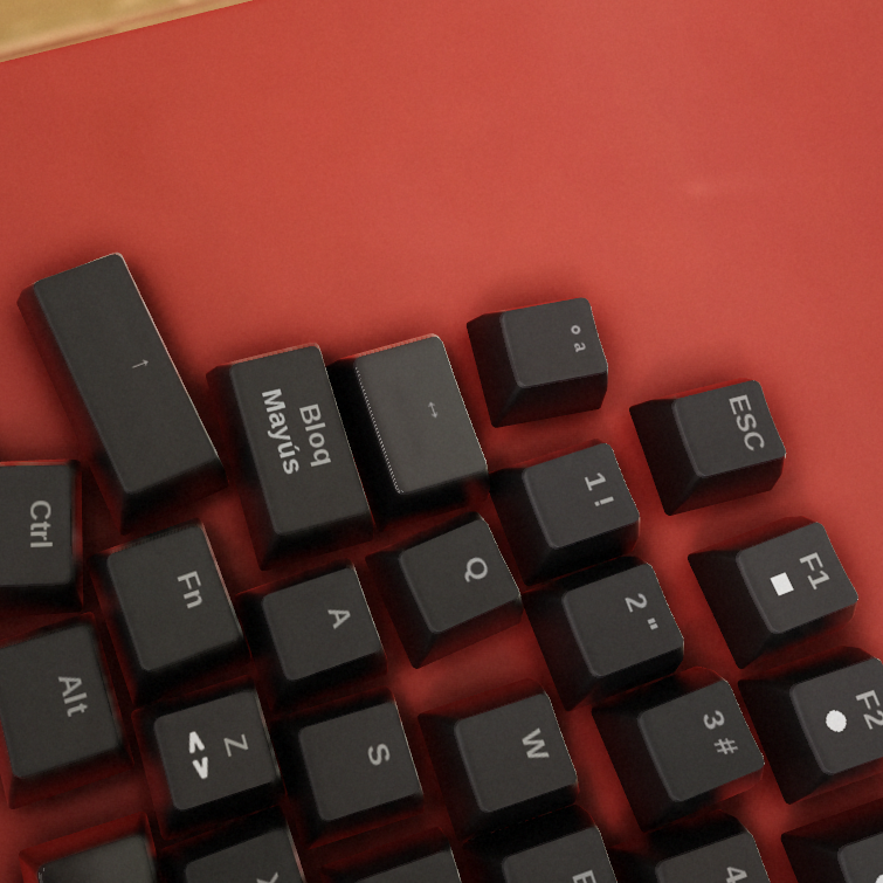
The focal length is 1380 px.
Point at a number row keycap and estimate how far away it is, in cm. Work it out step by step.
Position in the image: (684, 728)
Edge pixels: (615, 771), (743, 717)
Span in the image = √((743 - 615)² + (771 - 717)²) = 139 px
True span ≈ 2.0 cm
Distance = focal length · true span / span in the image = 1380 · 2.0 / 139 = 19.9 cm
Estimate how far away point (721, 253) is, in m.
0.23
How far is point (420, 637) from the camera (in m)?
0.20
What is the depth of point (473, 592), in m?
0.20
